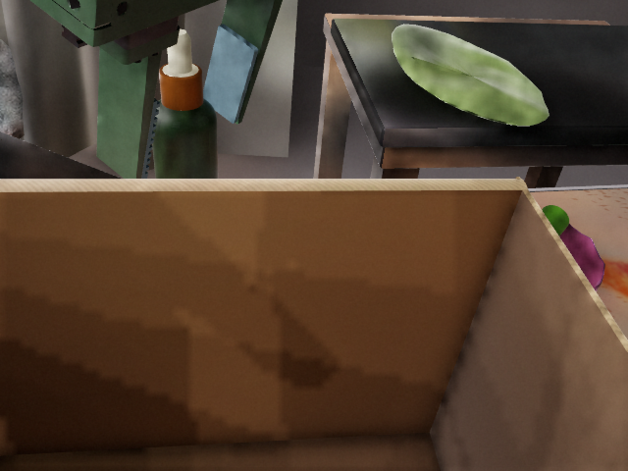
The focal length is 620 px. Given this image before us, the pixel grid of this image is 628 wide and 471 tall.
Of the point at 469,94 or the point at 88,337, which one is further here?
the point at 469,94

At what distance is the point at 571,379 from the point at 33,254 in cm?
13.3

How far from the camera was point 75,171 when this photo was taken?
870 mm

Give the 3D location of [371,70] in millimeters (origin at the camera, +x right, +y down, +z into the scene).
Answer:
(57, -165, 614)

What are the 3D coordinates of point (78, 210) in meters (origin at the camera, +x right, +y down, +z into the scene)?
(-0.057, -0.006, 0.150)

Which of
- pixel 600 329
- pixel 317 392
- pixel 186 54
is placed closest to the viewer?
pixel 600 329

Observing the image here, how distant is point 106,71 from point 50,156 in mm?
722

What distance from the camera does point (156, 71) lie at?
0.23 metres

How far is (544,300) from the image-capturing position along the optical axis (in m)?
0.15

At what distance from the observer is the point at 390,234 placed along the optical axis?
6.54 inches

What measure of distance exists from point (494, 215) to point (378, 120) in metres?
0.38

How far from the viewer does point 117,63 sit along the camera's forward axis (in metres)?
0.23

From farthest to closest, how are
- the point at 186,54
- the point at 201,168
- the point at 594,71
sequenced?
the point at 594,71
the point at 201,168
the point at 186,54

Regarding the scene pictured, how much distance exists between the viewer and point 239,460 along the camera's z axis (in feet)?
0.70

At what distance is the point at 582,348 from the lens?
0.443ft

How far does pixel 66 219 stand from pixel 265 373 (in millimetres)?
80

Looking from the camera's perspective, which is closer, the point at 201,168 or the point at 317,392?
the point at 317,392

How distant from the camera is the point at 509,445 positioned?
167 mm

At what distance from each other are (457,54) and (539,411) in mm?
517

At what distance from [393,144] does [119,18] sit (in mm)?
377

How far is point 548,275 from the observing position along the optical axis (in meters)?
0.15

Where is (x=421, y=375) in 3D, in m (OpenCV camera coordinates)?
(0.036, 0.047, 0.207)

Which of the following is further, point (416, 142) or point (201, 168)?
point (416, 142)
